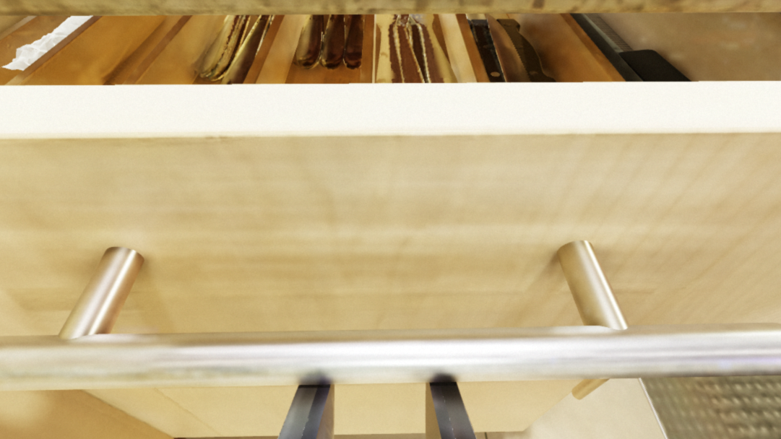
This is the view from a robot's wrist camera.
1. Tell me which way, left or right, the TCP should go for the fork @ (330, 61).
Left
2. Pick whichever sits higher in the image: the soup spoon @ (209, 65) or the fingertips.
The soup spoon @ (209, 65)
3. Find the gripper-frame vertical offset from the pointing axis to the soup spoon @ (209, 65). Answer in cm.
Up by 13.7 cm
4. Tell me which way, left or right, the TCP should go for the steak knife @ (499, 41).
Right
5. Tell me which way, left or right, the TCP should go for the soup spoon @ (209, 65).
Left
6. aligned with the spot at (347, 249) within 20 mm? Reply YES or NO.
NO
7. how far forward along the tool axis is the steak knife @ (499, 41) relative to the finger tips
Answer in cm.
~19.1 cm
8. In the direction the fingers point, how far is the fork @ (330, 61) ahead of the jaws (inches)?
~6.7 in
